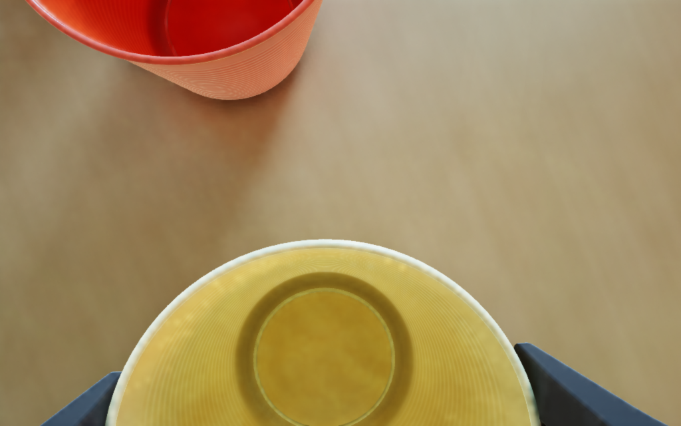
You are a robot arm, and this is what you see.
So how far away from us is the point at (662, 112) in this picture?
approximately 8.0 inches
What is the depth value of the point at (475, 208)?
approximately 7.8 inches
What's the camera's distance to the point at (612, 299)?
approximately 7.9 inches
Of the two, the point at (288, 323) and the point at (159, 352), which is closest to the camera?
the point at (159, 352)
